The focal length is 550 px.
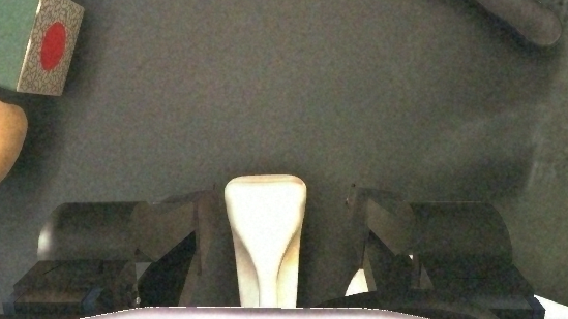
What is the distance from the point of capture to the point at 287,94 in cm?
22.2

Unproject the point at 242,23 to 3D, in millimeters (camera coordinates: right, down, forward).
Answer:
(-17, -55, 220)

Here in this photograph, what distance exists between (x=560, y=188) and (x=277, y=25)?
0.440 feet

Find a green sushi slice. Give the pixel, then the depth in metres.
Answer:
(18, 11), 0.183 metres

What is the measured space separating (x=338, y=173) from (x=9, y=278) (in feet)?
0.472

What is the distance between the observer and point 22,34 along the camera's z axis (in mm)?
184

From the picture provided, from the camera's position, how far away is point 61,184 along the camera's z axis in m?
0.226

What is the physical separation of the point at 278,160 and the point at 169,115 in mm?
49

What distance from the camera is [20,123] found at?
20.5cm

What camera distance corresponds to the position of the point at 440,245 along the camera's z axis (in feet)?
0.375

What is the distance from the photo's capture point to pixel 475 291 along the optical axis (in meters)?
0.104

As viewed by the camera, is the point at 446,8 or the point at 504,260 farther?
the point at 446,8

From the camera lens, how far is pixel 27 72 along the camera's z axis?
0.619ft

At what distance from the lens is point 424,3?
0.717 feet

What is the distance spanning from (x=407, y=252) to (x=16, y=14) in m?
0.149

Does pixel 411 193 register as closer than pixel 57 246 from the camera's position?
No

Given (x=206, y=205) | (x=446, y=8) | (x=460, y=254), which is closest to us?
(x=460, y=254)

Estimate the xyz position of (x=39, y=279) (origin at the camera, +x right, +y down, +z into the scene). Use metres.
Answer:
(-0.048, 0.024, 0.109)
